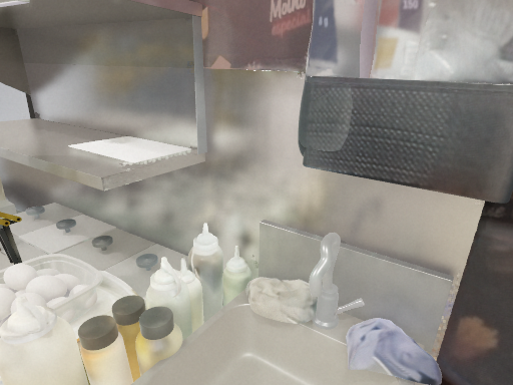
What would you say the width of the pale lavender cloth near 373,349 is? Measure in centimeters. 7 cm, roughly.
